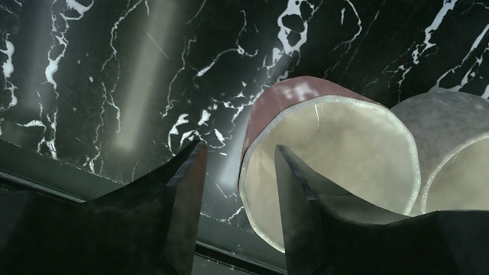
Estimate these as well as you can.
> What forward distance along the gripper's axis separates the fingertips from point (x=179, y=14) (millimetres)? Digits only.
119
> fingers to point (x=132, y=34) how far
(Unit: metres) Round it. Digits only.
0.14
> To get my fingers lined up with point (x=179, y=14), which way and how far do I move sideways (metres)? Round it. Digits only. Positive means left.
0.05
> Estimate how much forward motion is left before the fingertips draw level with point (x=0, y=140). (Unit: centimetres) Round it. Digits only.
7
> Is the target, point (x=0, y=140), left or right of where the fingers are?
left
